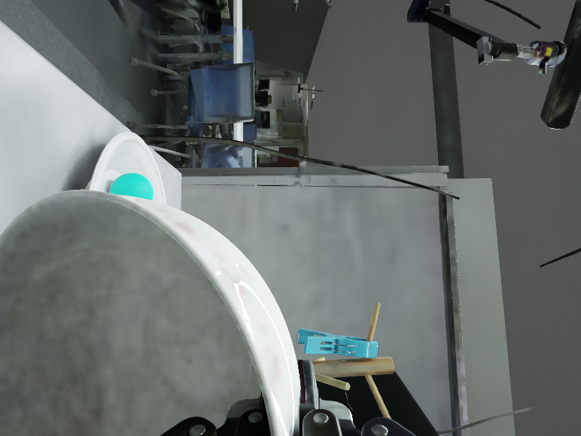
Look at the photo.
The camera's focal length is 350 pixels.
Operator: What's the z-distance of the blue clip at 310,343 from the camera in metres? Leave out the unit.
Robot: 0.501
Operator: Camera distance of the wooden stand at 328,372 in metres? Leave out the unit.
Robot: 0.521
Operator: So which is further, pixel 223,411 or pixel 384,240?
Robot: pixel 384,240
Operator: How far away does pixel 207,245 sit from the point where this was shot in metres? Leave out the unit.
Robot: 0.127
Operator: Which has the larger distance to the camera, pixel 445,206 or pixel 4,360?
Robot: pixel 445,206
Operator: I'd like to know the distance between pixel 384,240 and the blue clip at 310,343. I need it in metres. Leave out the unit.
Robot: 0.863
Operator: Measure pixel 469,403 to the wooden stand at 328,372, straight line. I need it in metres. Leave out the unit.
Robot: 1.063
